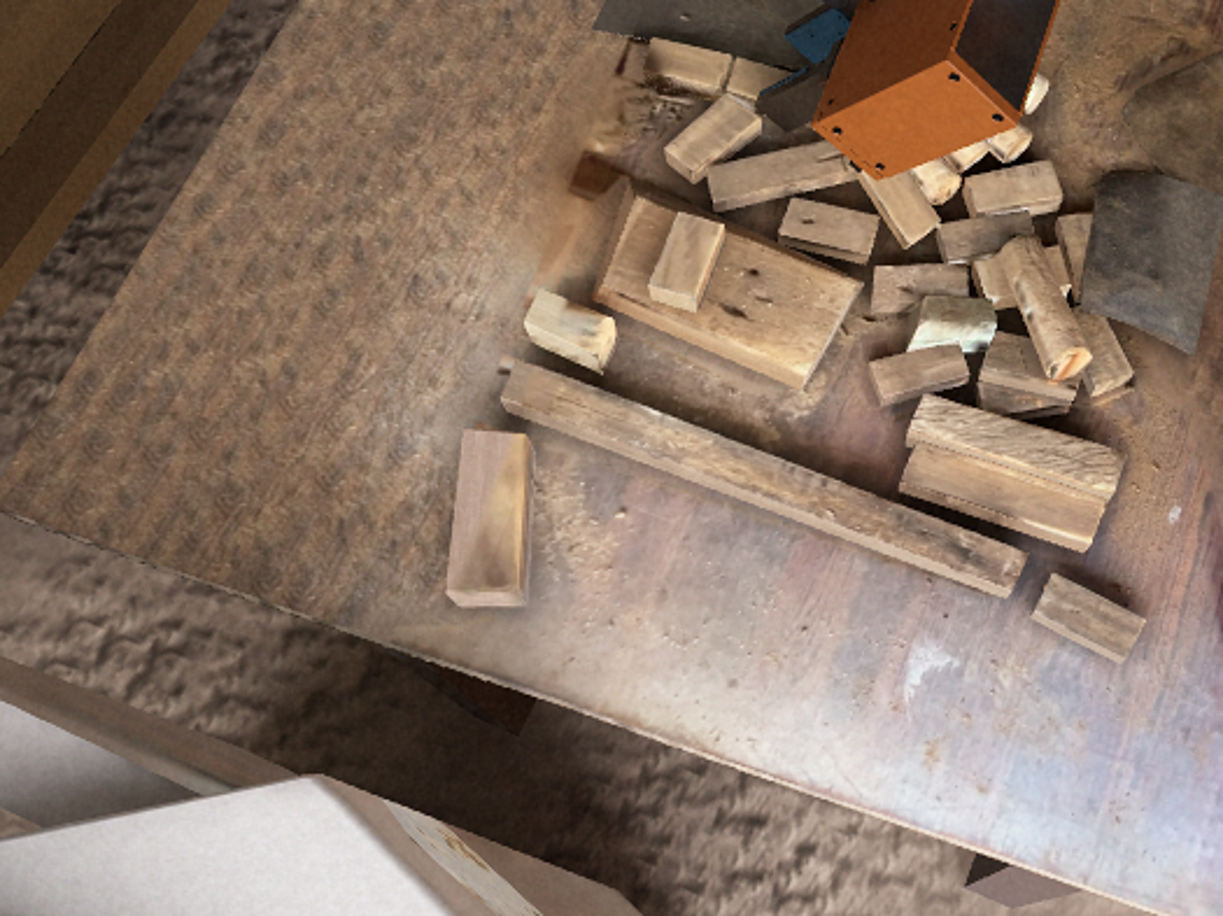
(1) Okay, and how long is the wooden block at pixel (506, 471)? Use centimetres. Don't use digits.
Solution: eight centimetres
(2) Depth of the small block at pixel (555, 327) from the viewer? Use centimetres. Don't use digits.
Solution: sixty-two centimetres
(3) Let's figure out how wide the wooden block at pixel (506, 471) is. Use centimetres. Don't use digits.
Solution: three centimetres
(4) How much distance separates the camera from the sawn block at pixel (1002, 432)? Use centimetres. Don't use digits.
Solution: sixty centimetres
